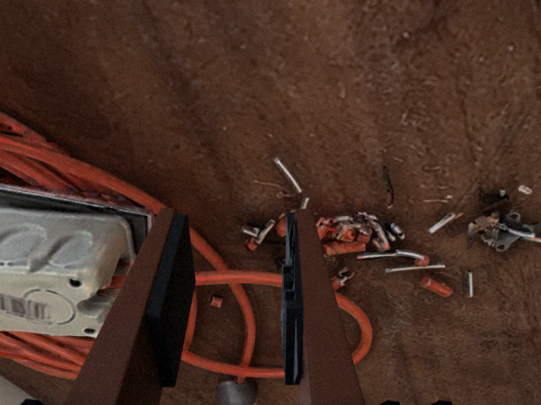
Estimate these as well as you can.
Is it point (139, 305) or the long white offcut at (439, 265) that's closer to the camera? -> point (139, 305)
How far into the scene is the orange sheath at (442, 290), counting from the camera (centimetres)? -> 28.9 centimeters
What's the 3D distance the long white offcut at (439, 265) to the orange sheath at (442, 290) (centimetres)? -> 2.0 centimeters
